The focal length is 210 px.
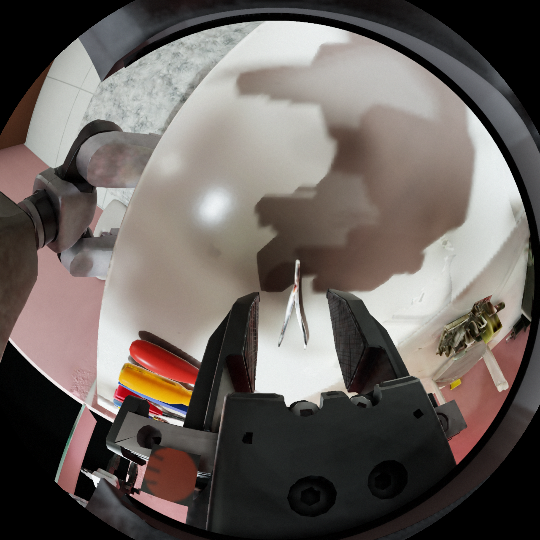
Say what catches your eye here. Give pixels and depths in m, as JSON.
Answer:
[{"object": "circuit board", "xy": [461, 336], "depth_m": 0.137}, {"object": "orange handled screwdriver", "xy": [163, 384], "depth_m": 0.168}, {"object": "metal tweezers", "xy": [295, 291], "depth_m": 0.110}]

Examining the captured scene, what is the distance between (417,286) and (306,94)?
0.427ft

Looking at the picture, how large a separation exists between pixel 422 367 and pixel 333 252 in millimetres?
204

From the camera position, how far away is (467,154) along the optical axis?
0.068 meters

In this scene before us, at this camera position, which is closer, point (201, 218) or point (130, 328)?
point (201, 218)

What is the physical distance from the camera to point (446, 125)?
6.2 cm

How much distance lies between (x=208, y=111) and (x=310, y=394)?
246 mm

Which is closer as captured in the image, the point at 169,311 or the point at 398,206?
the point at 398,206

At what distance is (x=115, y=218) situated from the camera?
85.5 cm

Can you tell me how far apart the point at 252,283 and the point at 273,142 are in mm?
74

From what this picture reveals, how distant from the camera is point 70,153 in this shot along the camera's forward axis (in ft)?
0.585

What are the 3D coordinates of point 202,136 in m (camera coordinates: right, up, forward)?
(-0.030, 0.059, 0.075)

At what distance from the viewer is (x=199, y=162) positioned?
8.2 cm

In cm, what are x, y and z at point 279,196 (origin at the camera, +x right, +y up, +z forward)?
(0.4, 3.3, 9.0)

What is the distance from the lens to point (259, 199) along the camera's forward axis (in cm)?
9.1

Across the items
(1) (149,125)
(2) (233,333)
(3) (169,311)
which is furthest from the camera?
(1) (149,125)

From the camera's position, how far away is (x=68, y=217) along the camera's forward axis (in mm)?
207

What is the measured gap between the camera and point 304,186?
88 millimetres
